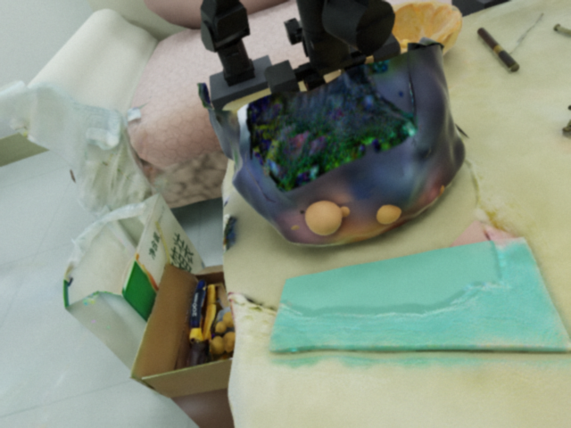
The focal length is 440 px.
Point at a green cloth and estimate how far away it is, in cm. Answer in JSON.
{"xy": [422, 296], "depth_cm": 38.7}
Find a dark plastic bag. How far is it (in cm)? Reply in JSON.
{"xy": [397, 120], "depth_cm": 40.3}
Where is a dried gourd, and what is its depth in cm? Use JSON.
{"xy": [328, 218], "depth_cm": 41.7}
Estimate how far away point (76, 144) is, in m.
1.068
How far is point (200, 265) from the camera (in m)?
1.042
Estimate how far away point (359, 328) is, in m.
0.381
